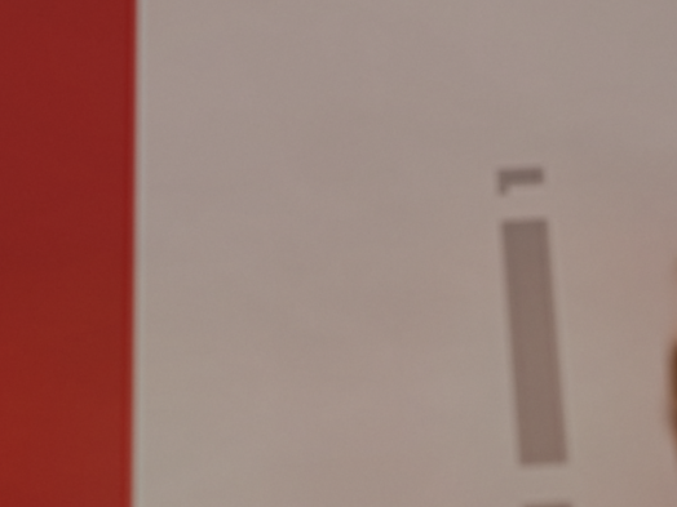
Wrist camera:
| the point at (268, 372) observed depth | 0.139 m |
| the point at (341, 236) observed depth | 0.143 m |
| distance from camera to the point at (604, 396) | 0.137 m |
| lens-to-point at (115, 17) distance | 0.151 m |
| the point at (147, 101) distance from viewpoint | 0.148 m |
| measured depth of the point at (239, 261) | 0.143 m |
